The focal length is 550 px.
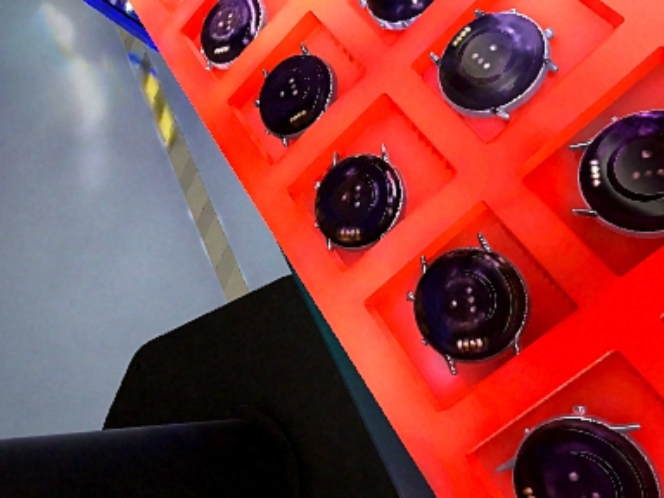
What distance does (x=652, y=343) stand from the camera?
0.556 ft

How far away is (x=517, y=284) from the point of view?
0.197m

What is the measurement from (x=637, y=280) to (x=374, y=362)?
0.096m

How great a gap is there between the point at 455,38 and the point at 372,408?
0.159 m

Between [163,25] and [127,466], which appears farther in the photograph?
[127,466]

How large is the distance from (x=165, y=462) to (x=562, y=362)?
0.441 meters

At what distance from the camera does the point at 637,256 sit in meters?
0.186

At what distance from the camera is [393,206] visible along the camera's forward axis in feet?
0.748

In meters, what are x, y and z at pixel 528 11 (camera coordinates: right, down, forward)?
(0.080, -0.097, 0.224)

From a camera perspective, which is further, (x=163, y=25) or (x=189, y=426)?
(x=189, y=426)

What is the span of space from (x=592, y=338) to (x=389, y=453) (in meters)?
0.095

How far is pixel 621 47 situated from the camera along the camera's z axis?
0.192 meters

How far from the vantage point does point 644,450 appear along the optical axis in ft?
0.564

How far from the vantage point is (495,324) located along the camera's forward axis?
19.6 cm

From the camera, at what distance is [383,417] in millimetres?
231

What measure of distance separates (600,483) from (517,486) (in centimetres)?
2.6

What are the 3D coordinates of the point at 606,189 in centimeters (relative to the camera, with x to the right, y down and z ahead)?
(9.3, -2.0, 18.6)

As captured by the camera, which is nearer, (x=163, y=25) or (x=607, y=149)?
(x=607, y=149)

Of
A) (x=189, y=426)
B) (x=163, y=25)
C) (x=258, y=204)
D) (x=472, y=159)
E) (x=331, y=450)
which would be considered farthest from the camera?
(x=331, y=450)

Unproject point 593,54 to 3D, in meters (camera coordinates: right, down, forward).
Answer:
(0.094, -0.069, 0.197)

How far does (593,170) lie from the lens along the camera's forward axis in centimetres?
19.0

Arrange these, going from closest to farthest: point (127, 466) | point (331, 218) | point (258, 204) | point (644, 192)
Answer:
point (644, 192)
point (331, 218)
point (258, 204)
point (127, 466)

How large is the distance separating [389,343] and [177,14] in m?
0.236
